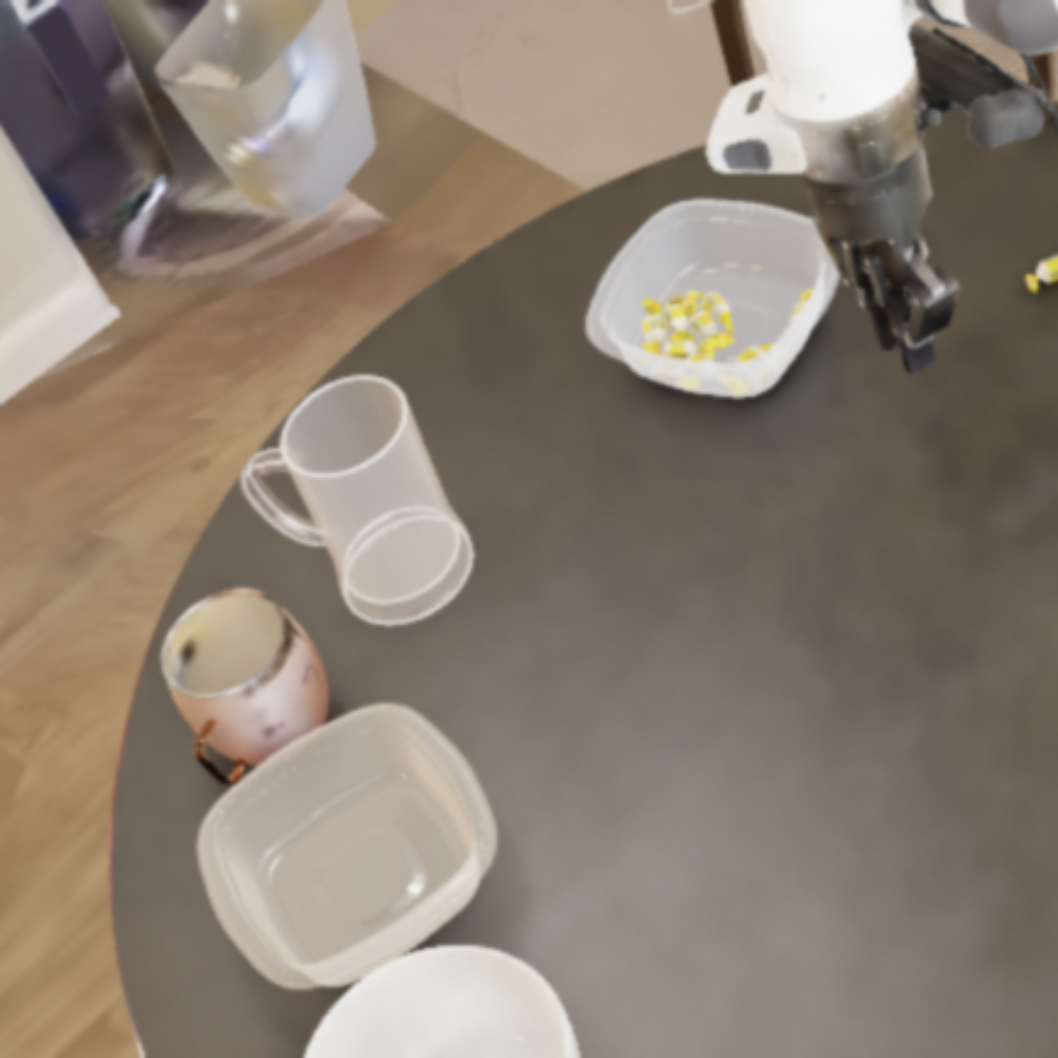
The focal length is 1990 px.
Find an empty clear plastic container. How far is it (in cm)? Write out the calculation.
Pixel: (402, 841)
Endpoints: (225, 929), (470, 766)
Size in pixels = √((470 − 225)² + (929 − 766)²) = 294 px
Actual size ≈ 17.8 cm
Distance = focal length × actual size ÷ size in pixels = 1990 × 17.8 ÷ 294 = 120.5 cm
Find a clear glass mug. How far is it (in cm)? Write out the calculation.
Pixel: (368, 483)
Endpoints: (294, 413), (460, 588)
Size in pixels = √((460 − 294)² + (588 − 413)²) = 241 px
Actual size ≈ 17.1 cm
Distance = focal length × actual size ÷ size in pixels = 1990 × 17.1 ÷ 241 = 141.2 cm
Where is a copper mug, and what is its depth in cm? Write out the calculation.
Pixel: (248, 667)
Endpoints: (183, 714), (305, 633)
Size in pixels = √((305 − 183)² + (714 − 633)²) = 146 px
Actual size ≈ 9.4 cm
Distance = focal length × actual size ÷ size in pixels = 1990 × 9.4 ÷ 146 = 128.1 cm
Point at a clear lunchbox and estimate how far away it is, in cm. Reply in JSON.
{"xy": [775, 263], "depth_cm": 152.1}
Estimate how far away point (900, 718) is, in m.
1.255
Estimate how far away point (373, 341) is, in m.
1.596
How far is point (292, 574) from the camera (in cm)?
146.0
